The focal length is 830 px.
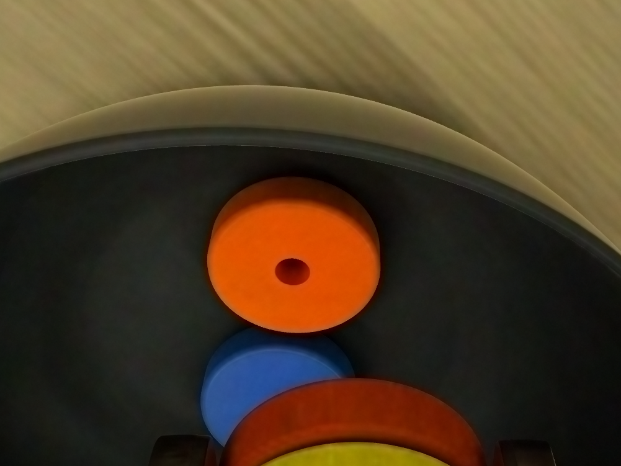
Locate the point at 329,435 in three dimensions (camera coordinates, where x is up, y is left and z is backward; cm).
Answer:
(-2.4, -0.2, -10.1)

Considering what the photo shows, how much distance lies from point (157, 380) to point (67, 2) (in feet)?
0.31

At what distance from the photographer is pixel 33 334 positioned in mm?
200

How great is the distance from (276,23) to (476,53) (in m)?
0.04

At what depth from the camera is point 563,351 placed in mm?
185

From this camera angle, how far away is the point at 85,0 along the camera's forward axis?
0.539ft

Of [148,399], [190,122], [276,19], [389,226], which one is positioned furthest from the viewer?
[148,399]

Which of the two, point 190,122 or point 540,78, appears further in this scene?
point 540,78

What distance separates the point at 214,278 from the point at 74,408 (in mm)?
62

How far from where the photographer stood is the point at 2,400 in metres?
0.20

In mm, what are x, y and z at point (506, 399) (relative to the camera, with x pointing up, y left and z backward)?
(-41, -48, -204)

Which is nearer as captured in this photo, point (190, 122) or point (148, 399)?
point (190, 122)

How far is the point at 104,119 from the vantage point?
0.12m

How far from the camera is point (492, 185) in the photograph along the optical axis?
108 millimetres

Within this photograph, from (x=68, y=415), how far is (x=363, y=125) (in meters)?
0.14

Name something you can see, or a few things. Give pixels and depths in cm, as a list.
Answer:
- orange circle [288,282]: 18.0 cm

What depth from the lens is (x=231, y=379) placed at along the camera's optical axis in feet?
0.64

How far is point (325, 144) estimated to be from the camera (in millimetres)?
106
